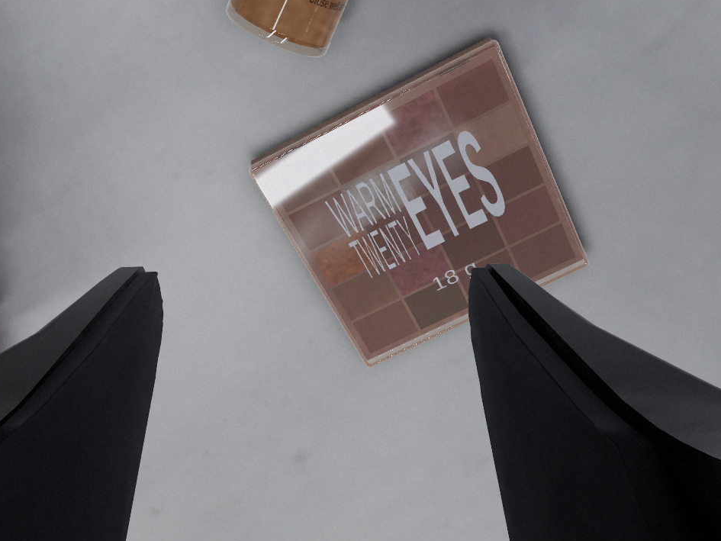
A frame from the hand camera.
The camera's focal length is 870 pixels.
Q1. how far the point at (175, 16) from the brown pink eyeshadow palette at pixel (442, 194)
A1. about 121 mm

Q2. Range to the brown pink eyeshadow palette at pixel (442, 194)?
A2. about 346 mm

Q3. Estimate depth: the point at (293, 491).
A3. about 427 mm

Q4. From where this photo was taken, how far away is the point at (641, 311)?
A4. about 399 mm

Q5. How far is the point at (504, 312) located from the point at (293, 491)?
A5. about 321 mm

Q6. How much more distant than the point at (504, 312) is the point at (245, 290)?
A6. about 244 mm

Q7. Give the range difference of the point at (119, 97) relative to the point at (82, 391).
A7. about 219 mm

